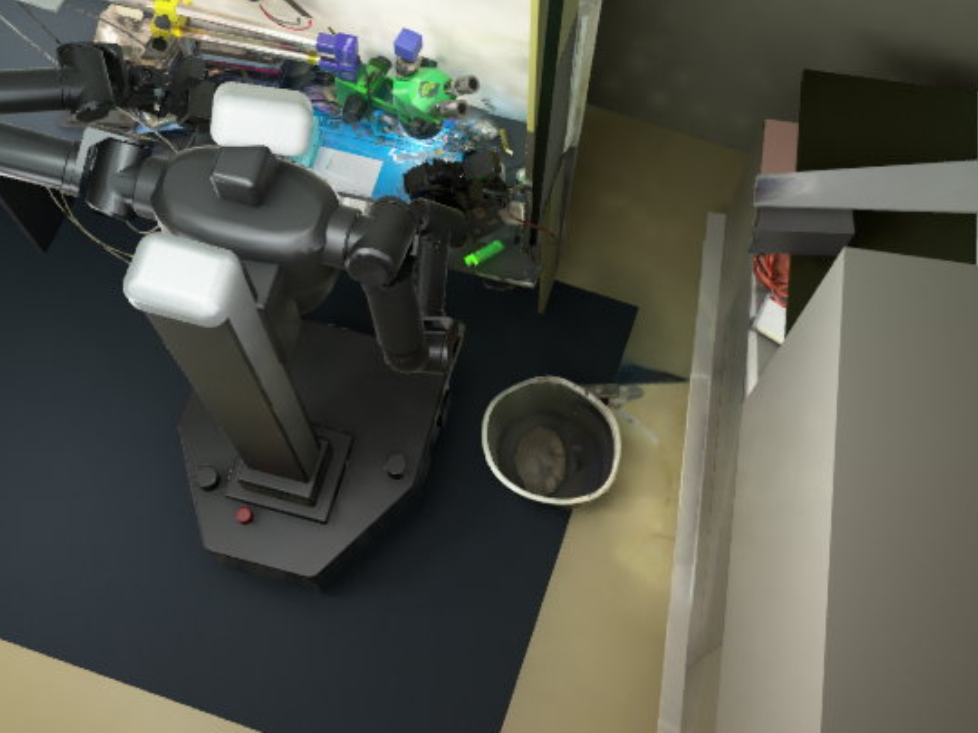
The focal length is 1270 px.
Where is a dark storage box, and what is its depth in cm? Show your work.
Position in the image: (821, 225)
Edge pixels: (751, 229), (854, 233)
Size in pixels = sqrt((854 - 751)**2 + (233 - 229)**2) = 103 px
True size ~ 19.8 cm
Distance from the camera = focal length * true size / size in pixels = 1270 * 19.8 / 103 = 244.1 cm
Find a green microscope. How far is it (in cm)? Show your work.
Position in the image: (330, 47)
Edge pixels: (146, 0), (367, 85)
Size in pixels = sqrt((367 - 146)**2 + (85 - 0)**2) = 237 px
True size ~ 45.8 cm
Distance from the camera = focal length * true size / size in pixels = 1270 * 45.8 / 237 = 245.4 cm
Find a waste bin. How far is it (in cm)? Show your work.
Position in the image: (584, 422)
Edge pixels: (482, 443), (620, 443)
Size in pixels = 620 - 482 = 138 px
True size ~ 34.0 cm
Distance from the camera = focal length * true size / size in pixels = 1270 * 34.0 / 138 = 312.9 cm
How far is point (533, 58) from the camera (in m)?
2.01
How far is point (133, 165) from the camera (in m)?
2.10
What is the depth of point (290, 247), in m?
2.04
